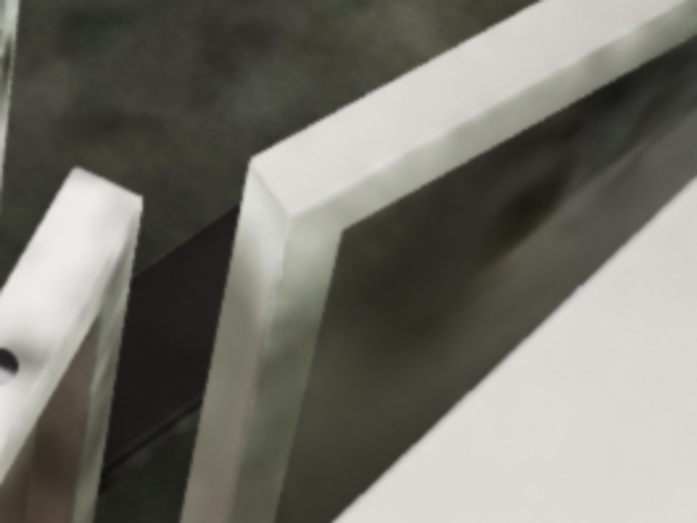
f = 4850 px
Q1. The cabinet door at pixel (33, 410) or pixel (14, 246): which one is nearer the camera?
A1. cabinet door at pixel (33, 410)

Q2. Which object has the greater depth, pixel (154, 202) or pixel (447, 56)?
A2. pixel (154, 202)

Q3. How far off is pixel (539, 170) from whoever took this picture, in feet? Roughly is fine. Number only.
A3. 4

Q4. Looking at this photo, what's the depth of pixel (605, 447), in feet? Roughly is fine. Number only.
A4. 4

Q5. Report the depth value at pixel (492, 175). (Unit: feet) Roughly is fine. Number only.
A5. 4

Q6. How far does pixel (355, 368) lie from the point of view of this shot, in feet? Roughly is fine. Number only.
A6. 5

